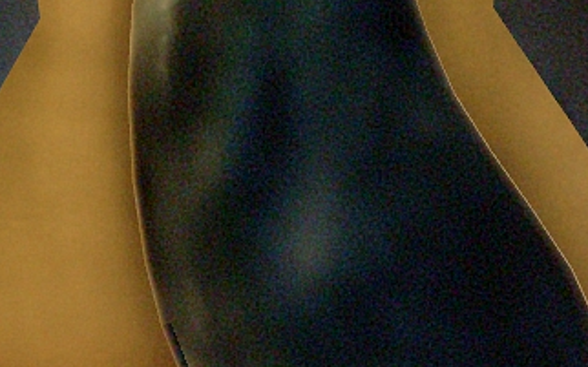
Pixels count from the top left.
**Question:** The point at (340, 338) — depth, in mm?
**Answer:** approximately 111 millimeters

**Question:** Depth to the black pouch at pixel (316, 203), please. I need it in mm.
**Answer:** approximately 110 millimeters

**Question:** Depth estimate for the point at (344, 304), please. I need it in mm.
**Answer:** approximately 111 millimeters

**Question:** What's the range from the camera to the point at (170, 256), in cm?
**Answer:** approximately 11.2 centimeters

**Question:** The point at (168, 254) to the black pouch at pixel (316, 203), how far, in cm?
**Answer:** approximately 1.9 centimeters

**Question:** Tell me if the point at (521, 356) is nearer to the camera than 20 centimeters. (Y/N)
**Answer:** Y

